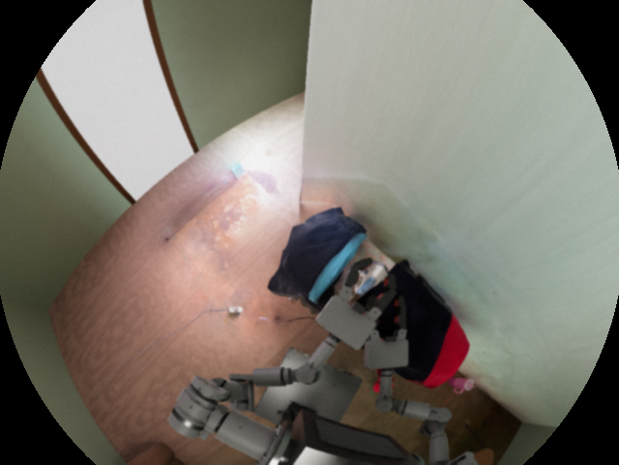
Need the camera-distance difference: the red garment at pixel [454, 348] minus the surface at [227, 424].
0.469 m

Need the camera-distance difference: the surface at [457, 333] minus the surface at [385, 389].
0.187 m

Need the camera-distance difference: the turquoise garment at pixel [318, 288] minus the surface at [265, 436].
0.552 m

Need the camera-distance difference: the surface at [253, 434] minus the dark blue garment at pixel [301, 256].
-0.618 m

